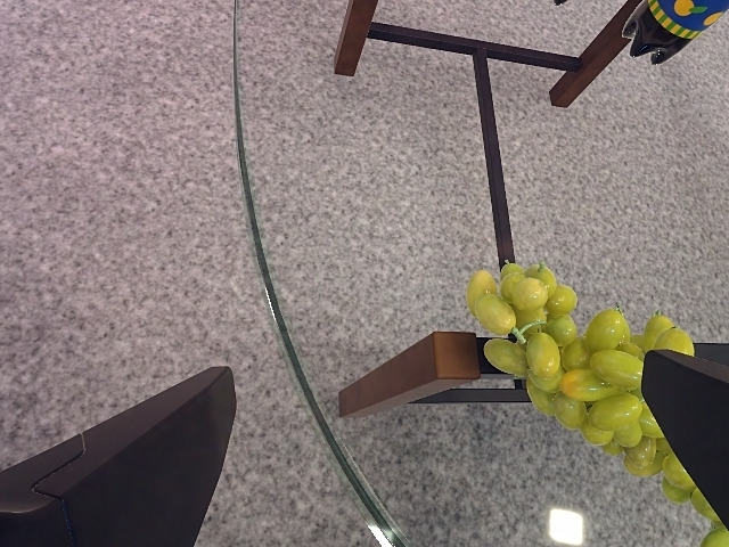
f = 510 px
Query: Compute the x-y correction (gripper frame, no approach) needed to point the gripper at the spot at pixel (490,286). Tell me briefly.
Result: Shift 7.1 cm right and 6.0 cm down.
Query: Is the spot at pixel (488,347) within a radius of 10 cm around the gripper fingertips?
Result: No
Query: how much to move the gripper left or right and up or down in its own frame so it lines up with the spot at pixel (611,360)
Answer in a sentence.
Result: It's 12.8 cm right and 8.4 cm down in the gripper's frame.
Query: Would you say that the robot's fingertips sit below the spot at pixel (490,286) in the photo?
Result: Yes.
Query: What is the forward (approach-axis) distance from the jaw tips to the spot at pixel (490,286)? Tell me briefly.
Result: Roughly 24.4 cm.
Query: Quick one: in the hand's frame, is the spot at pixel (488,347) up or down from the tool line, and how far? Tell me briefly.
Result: The gripper should go 9.5 cm down.
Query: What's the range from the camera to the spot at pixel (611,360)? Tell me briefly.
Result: The spot at pixel (611,360) sits about 30.1 cm away.
